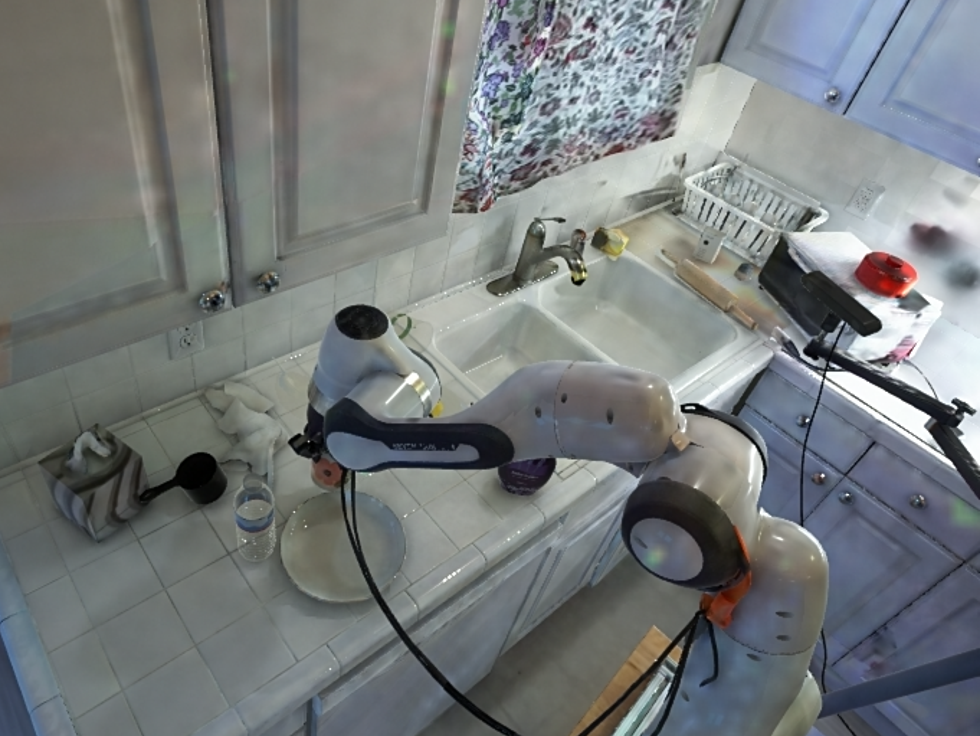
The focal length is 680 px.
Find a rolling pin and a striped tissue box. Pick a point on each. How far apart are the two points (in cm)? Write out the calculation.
Rolling pin: at (730, 301), depth ≈ 183.1 cm
Striped tissue box: at (91, 510), depth ≈ 108.5 cm
Offset in the image plane ≈ 141.0 cm
Depth offset = 183.1 - 108.5 = 74.6 cm
Total distance = sqrt(offset in the image plane^2 + depth offset^2) = sqrt(141.0^2 + 74.6^2) = 159.5 cm
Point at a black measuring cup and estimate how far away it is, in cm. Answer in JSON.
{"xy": [203, 488], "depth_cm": 117.8}
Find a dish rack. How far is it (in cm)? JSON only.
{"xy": [746, 223], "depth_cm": 207.1}
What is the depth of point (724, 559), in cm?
61.6
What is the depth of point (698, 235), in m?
2.176
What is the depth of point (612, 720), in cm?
115.8
